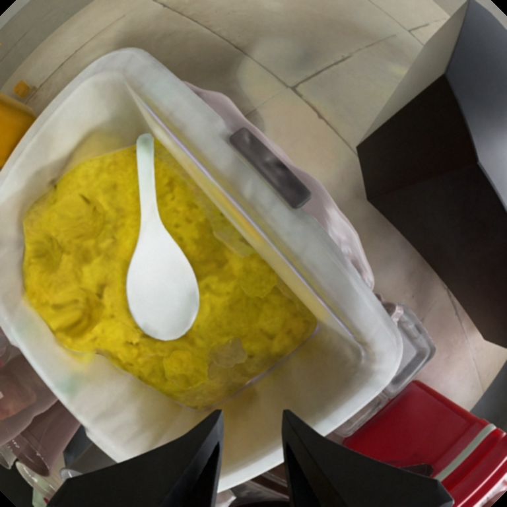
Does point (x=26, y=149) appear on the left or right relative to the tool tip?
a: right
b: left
b

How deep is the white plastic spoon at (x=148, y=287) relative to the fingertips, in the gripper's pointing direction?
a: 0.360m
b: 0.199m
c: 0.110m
c

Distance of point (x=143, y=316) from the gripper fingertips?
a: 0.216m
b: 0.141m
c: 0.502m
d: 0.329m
b

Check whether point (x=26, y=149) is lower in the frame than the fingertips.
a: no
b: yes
a

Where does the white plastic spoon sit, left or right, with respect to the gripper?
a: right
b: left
b

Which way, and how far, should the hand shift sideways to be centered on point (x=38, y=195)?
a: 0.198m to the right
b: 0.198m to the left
b

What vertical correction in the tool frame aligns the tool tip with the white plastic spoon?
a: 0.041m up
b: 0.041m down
a

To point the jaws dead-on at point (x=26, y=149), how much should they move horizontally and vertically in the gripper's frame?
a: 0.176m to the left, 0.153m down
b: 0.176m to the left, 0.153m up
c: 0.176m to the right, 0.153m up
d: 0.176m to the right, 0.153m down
b

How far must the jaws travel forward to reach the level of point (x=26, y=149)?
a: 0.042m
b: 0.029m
b

